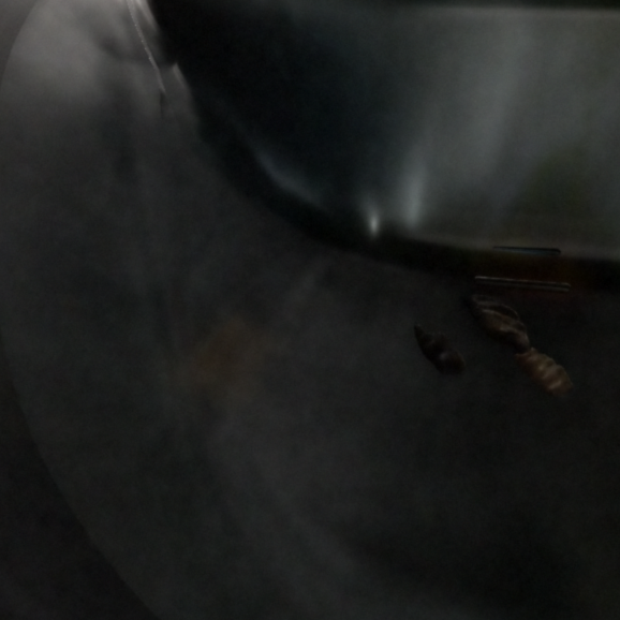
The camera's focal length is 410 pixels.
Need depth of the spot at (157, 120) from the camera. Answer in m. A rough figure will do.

0.13 m

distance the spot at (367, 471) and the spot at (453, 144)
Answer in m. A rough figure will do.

0.09 m

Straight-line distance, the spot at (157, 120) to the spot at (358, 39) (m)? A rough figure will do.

0.06 m

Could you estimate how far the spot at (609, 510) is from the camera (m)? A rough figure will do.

0.06 m

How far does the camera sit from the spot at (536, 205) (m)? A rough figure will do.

0.11 m

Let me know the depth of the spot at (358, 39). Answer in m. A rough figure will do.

0.10 m

